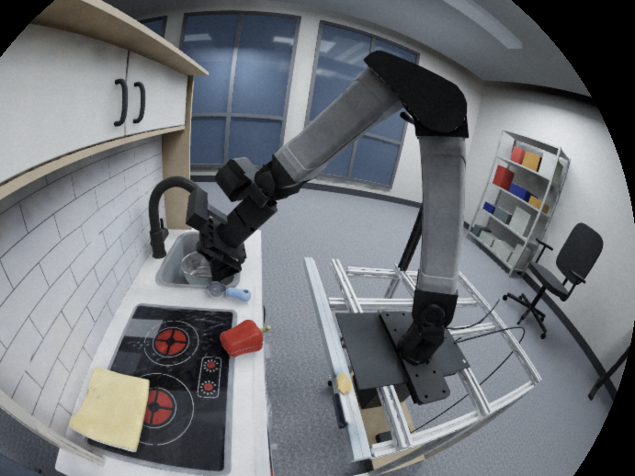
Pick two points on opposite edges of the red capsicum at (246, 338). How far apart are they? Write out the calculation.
True size ≈ 4.7 cm
Edge pixels: (242, 321), (250, 352)
Size in pixels = sqrt((250 - 242)^2 + (352 - 321)^2) = 32 px
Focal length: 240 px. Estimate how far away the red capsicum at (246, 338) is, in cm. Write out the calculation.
Depth = focal length * true size / size in pixels = 240 * 4.7 / 32 = 35.2 cm
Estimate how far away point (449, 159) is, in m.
0.206
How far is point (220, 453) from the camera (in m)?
0.224
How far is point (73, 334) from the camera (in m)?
0.244
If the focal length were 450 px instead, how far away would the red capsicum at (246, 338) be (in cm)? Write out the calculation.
Depth = focal length * true size / size in pixels = 450 * 4.7 / 32 = 66.1 cm
